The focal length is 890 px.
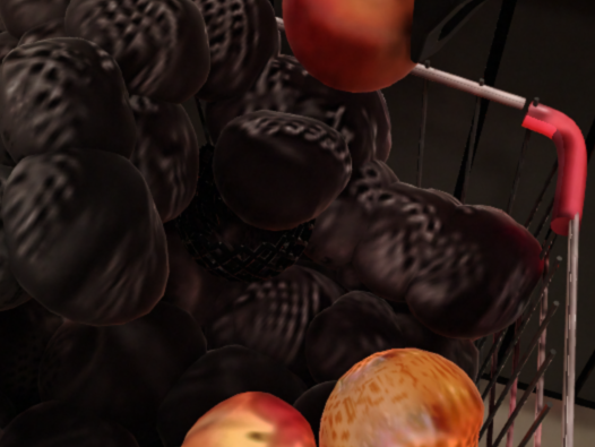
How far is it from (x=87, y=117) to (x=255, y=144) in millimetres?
108

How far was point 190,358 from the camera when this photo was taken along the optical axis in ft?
1.921

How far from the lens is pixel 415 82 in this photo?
75.8 centimetres

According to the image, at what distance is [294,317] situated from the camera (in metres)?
0.586

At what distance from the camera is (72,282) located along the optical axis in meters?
0.460

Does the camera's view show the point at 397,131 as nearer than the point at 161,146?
No

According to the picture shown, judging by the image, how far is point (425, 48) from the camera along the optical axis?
1.211 feet

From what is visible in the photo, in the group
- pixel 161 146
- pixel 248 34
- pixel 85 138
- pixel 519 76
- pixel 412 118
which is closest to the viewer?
pixel 85 138

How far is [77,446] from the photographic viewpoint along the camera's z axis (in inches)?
21.02

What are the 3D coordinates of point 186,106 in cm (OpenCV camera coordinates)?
(-10.8, -11.3, 87.1)

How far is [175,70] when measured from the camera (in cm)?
51.4

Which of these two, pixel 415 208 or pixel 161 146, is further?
pixel 415 208

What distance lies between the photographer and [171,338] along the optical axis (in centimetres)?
57.9

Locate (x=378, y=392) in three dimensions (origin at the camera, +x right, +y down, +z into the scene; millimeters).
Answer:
(42, 87, 460)

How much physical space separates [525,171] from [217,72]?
13.97 inches

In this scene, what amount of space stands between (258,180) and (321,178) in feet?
0.130

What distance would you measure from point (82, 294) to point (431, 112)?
41.1cm
